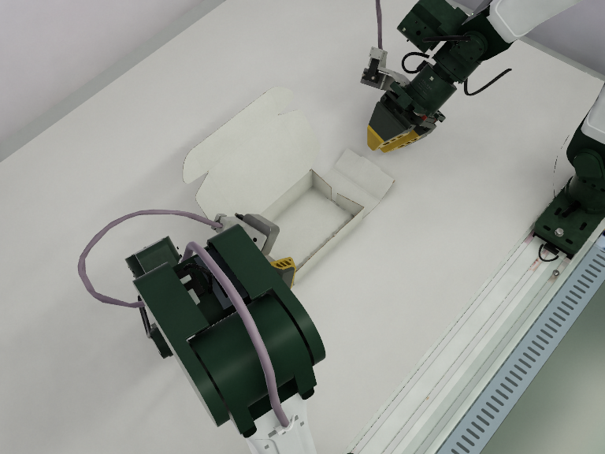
<question>Please estimate how far the surface at [9, 185] lies from the white cardboard box seen at [267, 141]. Use inches. Digits only.</question>
<answer>16.7</answer>
<question>Which is nearest the camera out of the white cardboard box seen at [267, 141] and the surface at [194, 4]?</question>
<answer>white cardboard box seen at [267, 141]</answer>
<question>Give an estimate of the distance between the surface at [258, 387] and the surface at [26, 167]. Use inches. Digits only.</question>
<answer>30.4</answer>
<question>Quick check: how far is the surface at [194, 4] from the surface at [334, 195] in inches? Digits only.</question>
<answer>20.9</answer>
